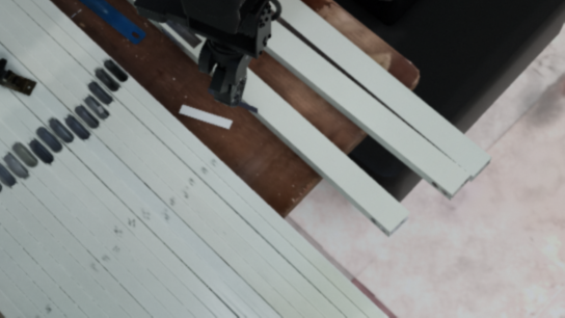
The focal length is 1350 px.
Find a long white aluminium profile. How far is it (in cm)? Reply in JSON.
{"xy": [162, 151], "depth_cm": 182.9}
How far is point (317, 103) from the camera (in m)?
1.91
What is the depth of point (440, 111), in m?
2.51
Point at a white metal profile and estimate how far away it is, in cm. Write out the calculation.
Pixel: (329, 80)
Edges: (353, 122), (373, 97)
Apparent size = √((373 - 353)² + (122 - 97)²) = 32 px
True size ≈ 4.4 cm
Depth = focal length × true size / apparent size = 1350 × 4.4 / 32 = 185.6 cm
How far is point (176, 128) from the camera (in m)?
1.84
